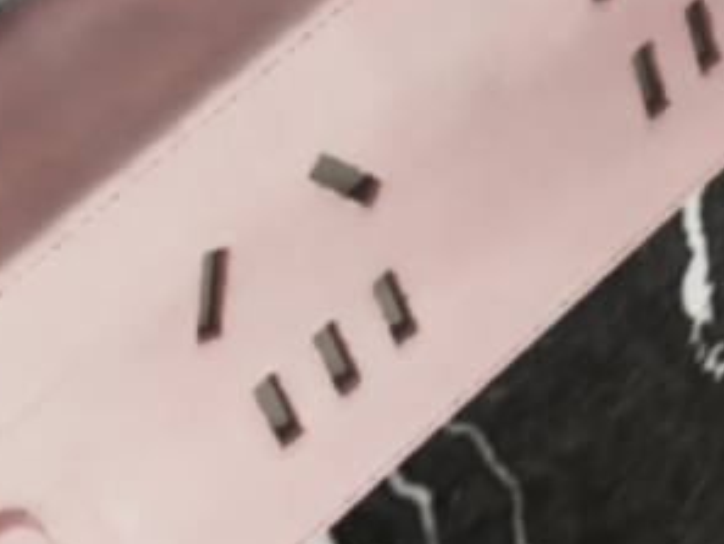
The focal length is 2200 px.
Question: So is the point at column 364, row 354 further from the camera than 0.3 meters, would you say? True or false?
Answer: false

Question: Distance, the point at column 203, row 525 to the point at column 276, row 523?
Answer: 0.008 meters

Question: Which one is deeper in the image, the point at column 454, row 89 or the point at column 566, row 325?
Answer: the point at column 566, row 325

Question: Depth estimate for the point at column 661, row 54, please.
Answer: 0.184 meters

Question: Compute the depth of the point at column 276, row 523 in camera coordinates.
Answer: 0.177 meters

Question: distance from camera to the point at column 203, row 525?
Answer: 0.171 meters

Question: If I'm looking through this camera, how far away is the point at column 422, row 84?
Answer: 0.167 meters

